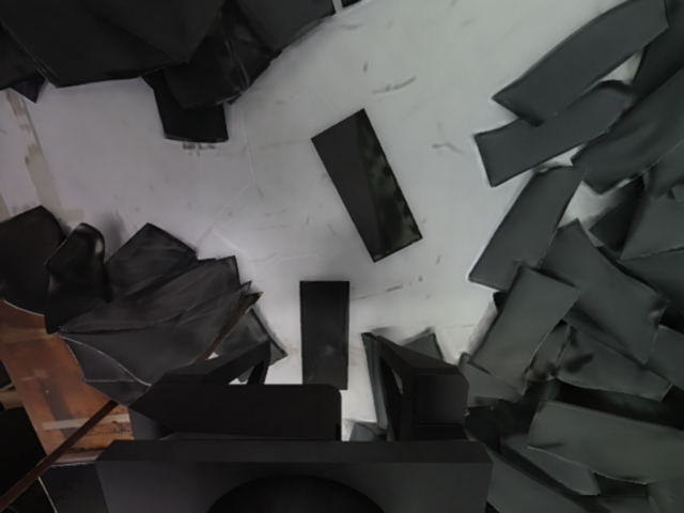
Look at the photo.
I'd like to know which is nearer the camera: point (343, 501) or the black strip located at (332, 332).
point (343, 501)
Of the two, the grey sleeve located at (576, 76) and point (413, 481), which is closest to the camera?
point (413, 481)
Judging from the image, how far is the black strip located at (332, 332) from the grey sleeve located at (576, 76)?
27.5 cm
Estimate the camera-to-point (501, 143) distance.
19.7 cm
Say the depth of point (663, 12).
16.3 cm
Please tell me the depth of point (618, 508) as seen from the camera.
17.3 cm
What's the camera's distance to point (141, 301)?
19.6 cm
